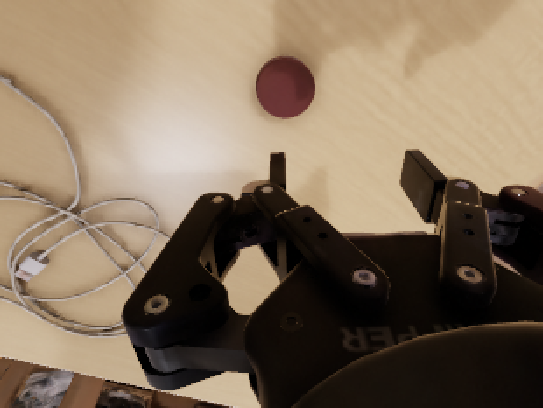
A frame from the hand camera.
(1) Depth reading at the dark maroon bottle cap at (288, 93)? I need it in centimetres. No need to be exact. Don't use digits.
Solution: Twenty-one centimetres.
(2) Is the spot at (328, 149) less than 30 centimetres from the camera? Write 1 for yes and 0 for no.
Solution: 1
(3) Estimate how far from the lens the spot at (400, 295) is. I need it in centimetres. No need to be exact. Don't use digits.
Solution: Eight centimetres.
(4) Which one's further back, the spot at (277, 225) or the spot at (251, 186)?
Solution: The spot at (251, 186).
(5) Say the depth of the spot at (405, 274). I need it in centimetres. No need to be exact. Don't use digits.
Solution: Eight centimetres.
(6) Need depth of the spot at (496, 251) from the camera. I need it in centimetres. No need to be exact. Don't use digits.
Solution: Twelve centimetres.
